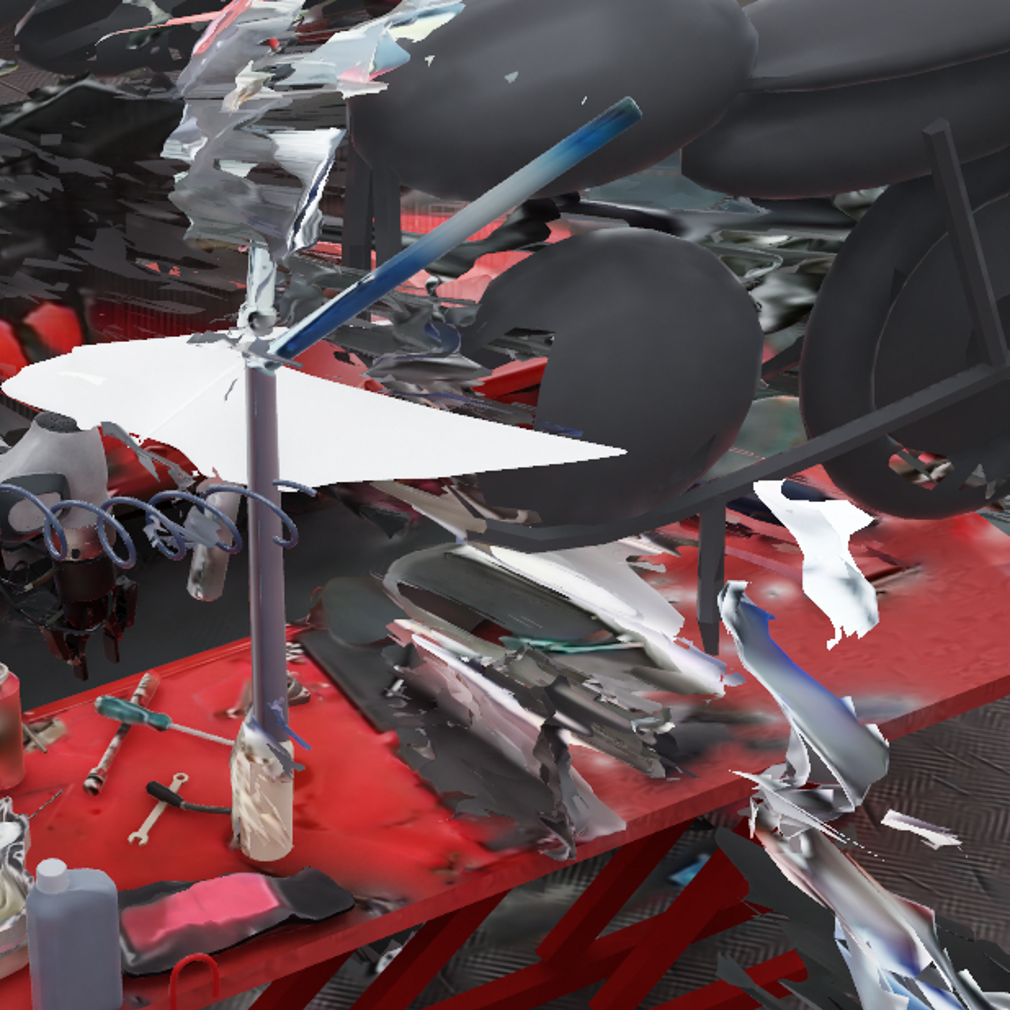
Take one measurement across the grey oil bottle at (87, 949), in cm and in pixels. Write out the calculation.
Physical size ≈ 10.4 cm
Endpoints: (29, 953), (119, 947)
Size in the image = √((119 - 29)² + (953 - 947)²) = 90 px
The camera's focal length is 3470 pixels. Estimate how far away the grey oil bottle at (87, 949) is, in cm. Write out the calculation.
Distance = focal length × physical size / size in the image = 3470 × 10.4 / 90 = 401.0 cm
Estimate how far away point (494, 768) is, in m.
4.333
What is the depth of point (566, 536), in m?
4.355
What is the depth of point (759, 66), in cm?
419.8
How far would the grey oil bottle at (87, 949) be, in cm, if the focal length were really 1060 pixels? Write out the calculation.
Distance = focal length × physical size / size in the image = 1060 × 10.4 / 90 = 122.5 cm
